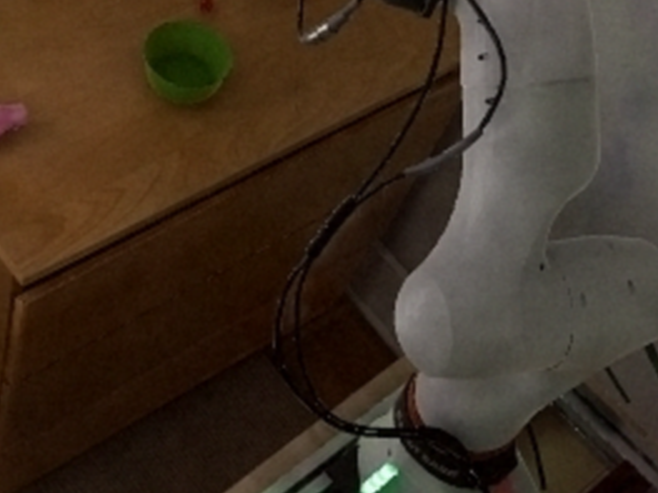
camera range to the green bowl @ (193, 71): 170 cm
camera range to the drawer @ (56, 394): 180 cm
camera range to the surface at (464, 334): 104 cm
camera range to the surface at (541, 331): 106 cm
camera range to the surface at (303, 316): 239 cm
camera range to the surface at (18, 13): 168 cm
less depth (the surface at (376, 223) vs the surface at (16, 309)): the surface at (16, 309)
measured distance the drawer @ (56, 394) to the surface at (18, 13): 55 cm
